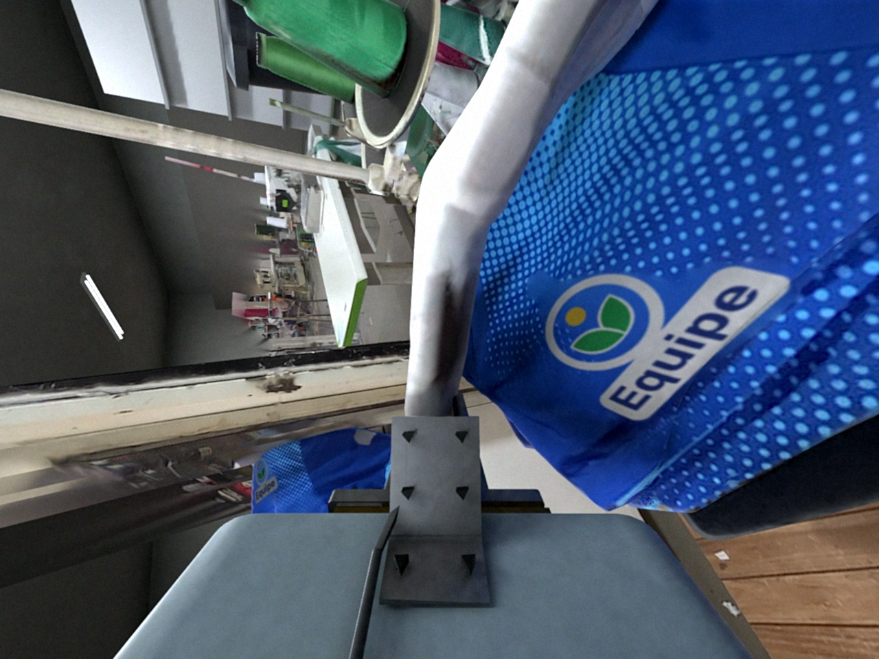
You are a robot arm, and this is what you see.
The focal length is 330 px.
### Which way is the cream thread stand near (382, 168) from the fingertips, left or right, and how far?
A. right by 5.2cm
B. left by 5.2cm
B

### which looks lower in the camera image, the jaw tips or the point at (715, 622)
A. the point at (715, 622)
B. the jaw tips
A

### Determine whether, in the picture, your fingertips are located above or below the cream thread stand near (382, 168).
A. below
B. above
A

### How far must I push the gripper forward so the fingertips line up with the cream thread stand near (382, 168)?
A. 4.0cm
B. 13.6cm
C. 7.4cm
B

